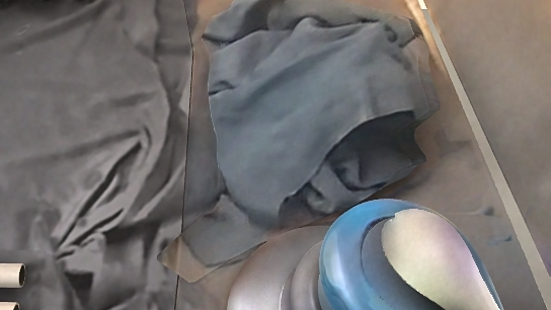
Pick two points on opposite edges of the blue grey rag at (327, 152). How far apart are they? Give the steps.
True size ≈ 13.3 cm
Edges: (214, 130), (412, 170)
Size in the image = √((412 − 214)² + (170 − 130)²) = 202 px
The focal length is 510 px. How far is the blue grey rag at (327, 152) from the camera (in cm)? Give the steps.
Depth = focal length × true size ÷ size in the image = 510 × 13.3 ÷ 202 = 33.6 cm
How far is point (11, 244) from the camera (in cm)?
30.2
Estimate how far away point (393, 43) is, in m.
0.359
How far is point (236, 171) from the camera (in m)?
0.334
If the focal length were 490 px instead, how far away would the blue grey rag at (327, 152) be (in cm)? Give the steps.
Depth = focal length × true size ÷ size in the image = 490 × 13.3 ÷ 202 = 32.3 cm
